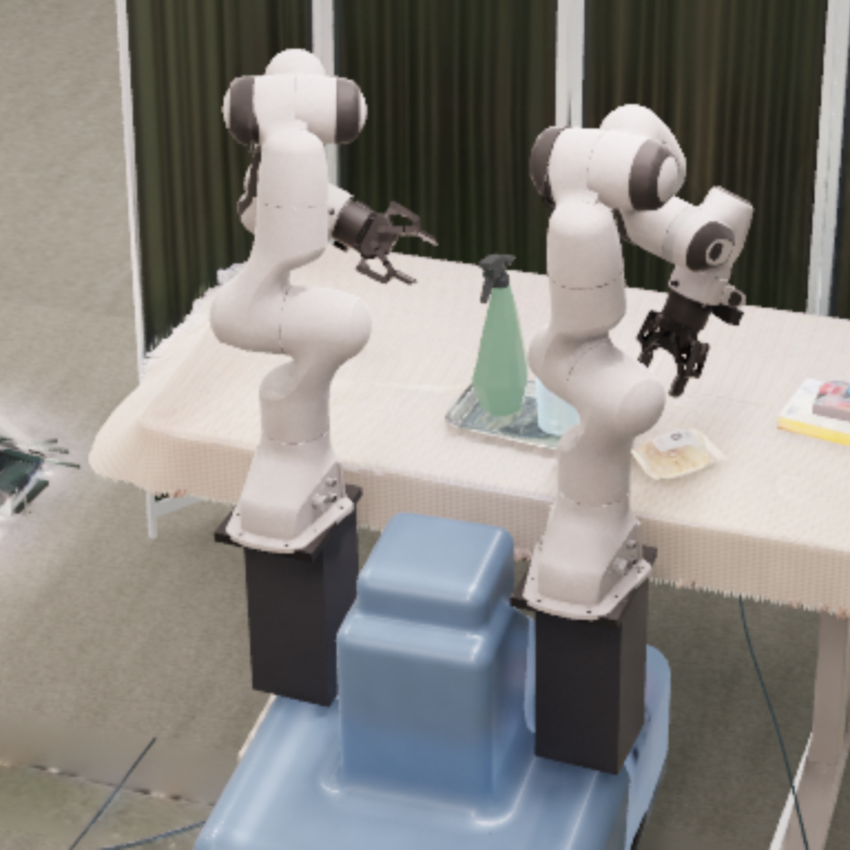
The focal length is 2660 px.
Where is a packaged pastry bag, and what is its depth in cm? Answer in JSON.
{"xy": [696, 446], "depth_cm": 436.3}
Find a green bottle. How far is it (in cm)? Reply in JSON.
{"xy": [499, 372], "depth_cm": 446.8}
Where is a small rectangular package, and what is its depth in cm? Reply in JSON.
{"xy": [833, 401], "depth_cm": 445.3}
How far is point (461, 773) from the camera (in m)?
4.14
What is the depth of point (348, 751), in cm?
419.5
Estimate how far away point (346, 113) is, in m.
4.09
